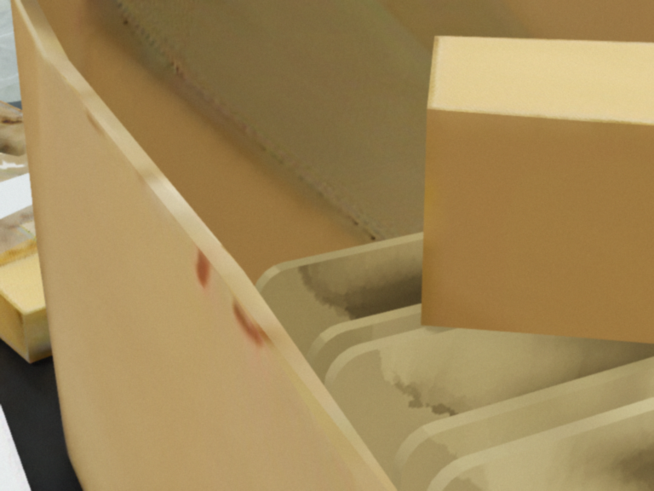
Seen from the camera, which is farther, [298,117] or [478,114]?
[298,117]

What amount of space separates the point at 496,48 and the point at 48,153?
0.297 feet

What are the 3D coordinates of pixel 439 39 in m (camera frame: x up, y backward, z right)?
(0.042, -0.237, 0.023)

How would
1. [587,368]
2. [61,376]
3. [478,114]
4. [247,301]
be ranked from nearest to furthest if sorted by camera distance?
[247,301] → [478,114] → [587,368] → [61,376]

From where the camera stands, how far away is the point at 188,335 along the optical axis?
168 millimetres

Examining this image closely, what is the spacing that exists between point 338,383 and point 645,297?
0.191 ft

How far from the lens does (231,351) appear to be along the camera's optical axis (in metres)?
0.151

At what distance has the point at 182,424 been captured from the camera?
0.593 feet

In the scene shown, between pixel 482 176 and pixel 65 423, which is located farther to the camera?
pixel 65 423

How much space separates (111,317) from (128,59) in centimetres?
8.4

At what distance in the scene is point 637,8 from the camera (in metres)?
0.314

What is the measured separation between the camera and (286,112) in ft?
0.961

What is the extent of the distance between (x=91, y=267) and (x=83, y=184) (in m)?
0.016

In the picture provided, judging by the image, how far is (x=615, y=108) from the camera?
203 millimetres

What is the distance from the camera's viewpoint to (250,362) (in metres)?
0.144

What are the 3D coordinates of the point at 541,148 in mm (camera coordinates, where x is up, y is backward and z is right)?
(17, -201, 37)

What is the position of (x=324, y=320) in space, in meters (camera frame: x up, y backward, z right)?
(-0.016, -0.249, 0.000)

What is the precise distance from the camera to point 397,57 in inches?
11.76

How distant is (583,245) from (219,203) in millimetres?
112

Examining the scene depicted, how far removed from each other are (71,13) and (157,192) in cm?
10.0

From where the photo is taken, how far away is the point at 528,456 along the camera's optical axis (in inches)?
7.42

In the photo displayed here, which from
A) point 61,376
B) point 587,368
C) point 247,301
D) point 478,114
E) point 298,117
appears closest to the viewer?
point 247,301
